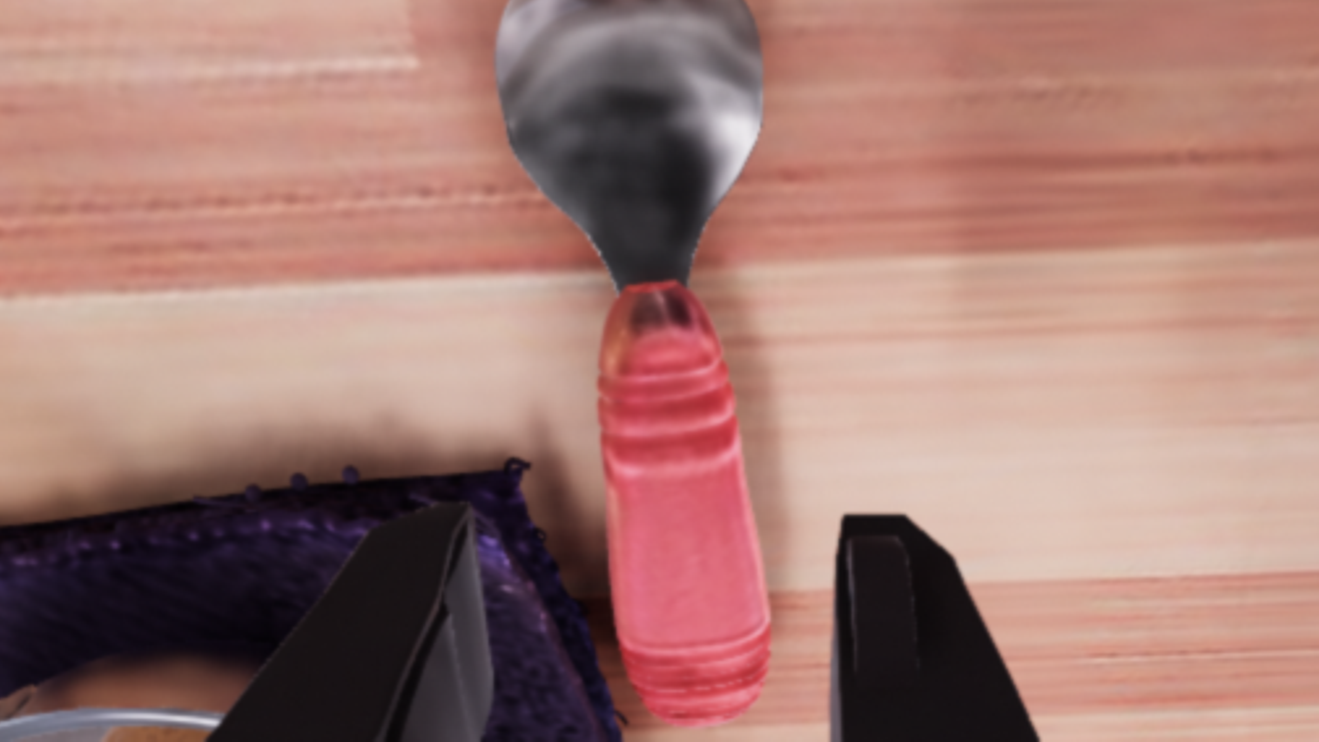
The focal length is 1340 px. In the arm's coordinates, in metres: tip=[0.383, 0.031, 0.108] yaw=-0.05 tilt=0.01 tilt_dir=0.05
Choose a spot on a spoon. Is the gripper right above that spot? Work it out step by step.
Spoon: pixel (628, 105)
Going straight down, the gripper lands at: (673, 406)
Error right in the image ≈ -0.005 m
Error up in the image ≈ 0.036 m
Image right, in the arm's axes = (cos(yaw), sin(yaw)) = (cos(-0.05), sin(-0.05)) = (0.999, -0.050)
Image up, in the arm's axes = (-sin(yaw), cos(yaw)) = (0.050, 0.999)
Move = error right × image right + error up × image up = -0.005 × (0.999, -0.050) + 0.036 × (0.050, 0.999) = (-0.003, 0.036) m
Goal = tip + move = (0.383, 0.031) + (-0.003, 0.036) = (0.380, 0.067) m
Distance to move = √((-0.003)² + 0.036²) = 0.036 m
Lined up (within 0.02 m)? 0.036 ≥ 0.02, so no
